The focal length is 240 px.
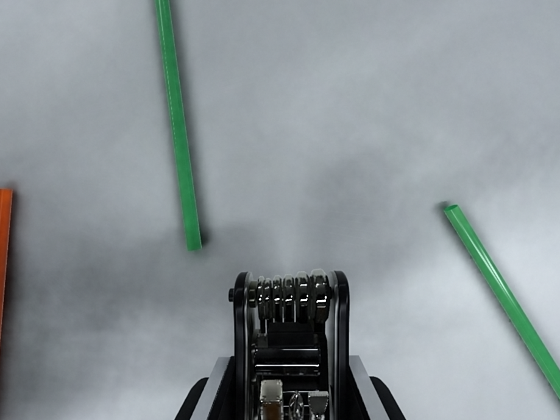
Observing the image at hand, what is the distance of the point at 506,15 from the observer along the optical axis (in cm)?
13.8

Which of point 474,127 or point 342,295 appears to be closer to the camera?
point 342,295

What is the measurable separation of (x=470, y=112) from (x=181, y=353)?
224 mm

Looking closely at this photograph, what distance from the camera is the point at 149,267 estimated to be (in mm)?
145

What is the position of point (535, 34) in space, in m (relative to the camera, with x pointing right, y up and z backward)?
(0.158, 0.108, -0.138)

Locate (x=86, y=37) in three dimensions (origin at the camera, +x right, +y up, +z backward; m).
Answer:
(-0.118, 0.106, -0.147)

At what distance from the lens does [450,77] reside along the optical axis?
0.457ft

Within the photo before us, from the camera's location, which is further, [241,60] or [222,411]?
[241,60]

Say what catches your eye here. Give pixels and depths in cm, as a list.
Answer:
- green stick (195,239): 13.7 cm

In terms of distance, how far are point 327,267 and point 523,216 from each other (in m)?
0.12

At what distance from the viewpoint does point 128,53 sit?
0.479 feet

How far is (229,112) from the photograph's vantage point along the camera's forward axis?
5.67 inches

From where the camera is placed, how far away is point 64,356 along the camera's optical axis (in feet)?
0.48

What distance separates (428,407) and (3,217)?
0.27m

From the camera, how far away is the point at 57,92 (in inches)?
5.81

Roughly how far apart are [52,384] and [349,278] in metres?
0.18

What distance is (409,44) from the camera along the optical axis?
0.14m
